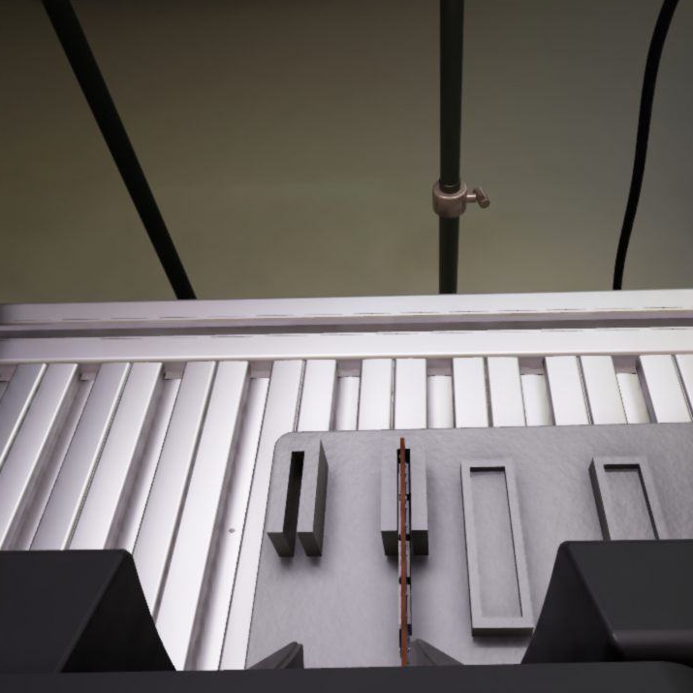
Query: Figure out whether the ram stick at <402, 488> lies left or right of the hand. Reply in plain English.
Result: Pretty sure it's right.
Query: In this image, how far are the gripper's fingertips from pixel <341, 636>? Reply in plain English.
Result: Around 6.6 cm, I'd say.
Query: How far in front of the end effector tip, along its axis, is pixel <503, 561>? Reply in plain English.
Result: Estimated 5.9 cm.
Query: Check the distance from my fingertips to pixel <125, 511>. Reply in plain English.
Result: Distance is 14.7 cm.
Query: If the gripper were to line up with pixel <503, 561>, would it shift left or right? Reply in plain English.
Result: I'd say right.
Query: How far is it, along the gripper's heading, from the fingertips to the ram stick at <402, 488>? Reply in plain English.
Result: I'd say 6.3 cm.
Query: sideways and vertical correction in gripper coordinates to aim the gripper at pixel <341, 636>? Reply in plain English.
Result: Shift 0.6 cm to the left and 4.6 cm down.
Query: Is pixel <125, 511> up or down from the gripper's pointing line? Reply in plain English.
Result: In gripper coordinates, the vertical direction toward pixel <125, 511> is down.
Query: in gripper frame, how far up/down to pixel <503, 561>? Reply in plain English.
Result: The gripper's vertical error to pixel <503, 561>, expressed in its own frame, is 2.9 cm down.
